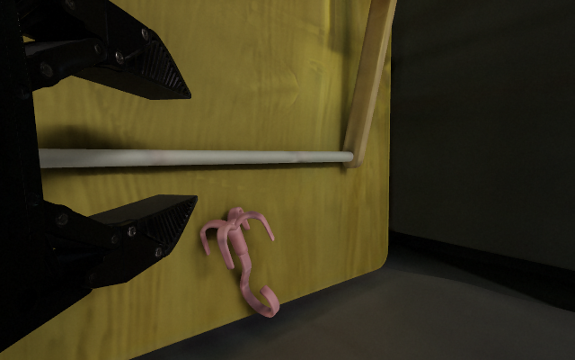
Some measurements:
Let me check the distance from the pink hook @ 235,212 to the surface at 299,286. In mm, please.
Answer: About 146 mm.
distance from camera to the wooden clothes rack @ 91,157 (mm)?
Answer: About 210 mm.
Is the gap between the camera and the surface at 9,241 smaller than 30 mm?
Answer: No.
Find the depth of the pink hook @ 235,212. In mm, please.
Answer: About 284 mm.
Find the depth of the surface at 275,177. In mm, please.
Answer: About 335 mm.
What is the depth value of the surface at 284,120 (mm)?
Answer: About 338 mm.
